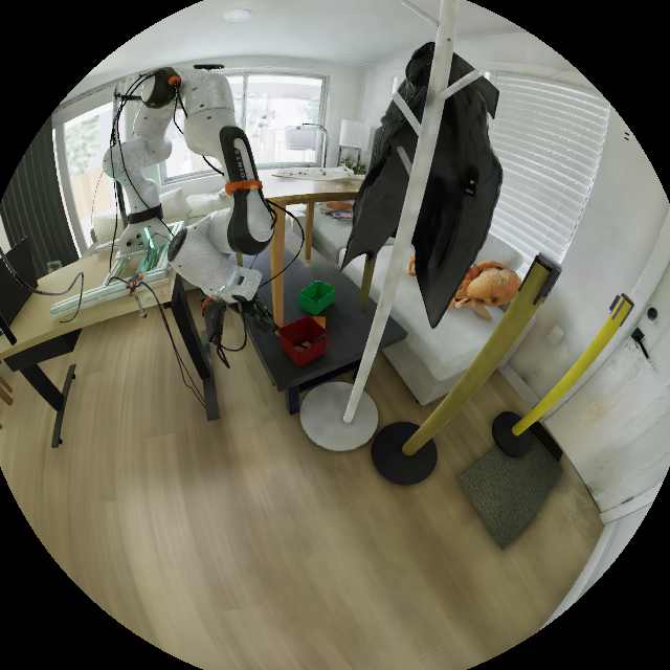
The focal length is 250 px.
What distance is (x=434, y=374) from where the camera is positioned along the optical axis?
0.995m

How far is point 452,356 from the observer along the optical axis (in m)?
0.936

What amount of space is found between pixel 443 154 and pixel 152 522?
172.8 centimetres

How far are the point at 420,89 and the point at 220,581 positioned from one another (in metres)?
1.562

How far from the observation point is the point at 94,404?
0.943 meters

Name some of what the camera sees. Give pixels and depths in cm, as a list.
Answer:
- white stand [348,409]: 105.1 cm
- red tub [292,330]: 86.4 cm
- green container [319,294]: 114.1 cm
- barrier post [397,454]: 99.1 cm

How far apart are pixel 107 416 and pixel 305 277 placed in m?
1.393

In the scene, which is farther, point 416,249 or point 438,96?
point 416,249

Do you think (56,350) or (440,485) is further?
(440,485)

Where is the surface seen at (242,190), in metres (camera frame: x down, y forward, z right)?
(-0.247, 0.352, -0.158)

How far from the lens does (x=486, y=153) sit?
0.383 metres

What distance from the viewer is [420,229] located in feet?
2.816

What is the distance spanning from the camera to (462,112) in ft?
1.227

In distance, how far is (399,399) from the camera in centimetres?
126.6

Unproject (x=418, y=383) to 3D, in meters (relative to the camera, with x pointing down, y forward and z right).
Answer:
(0.238, 1.149, 0.406)

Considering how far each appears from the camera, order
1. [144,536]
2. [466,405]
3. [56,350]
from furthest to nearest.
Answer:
[466,405] > [144,536] > [56,350]

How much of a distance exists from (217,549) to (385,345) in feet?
3.600

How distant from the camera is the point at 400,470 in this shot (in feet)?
3.107
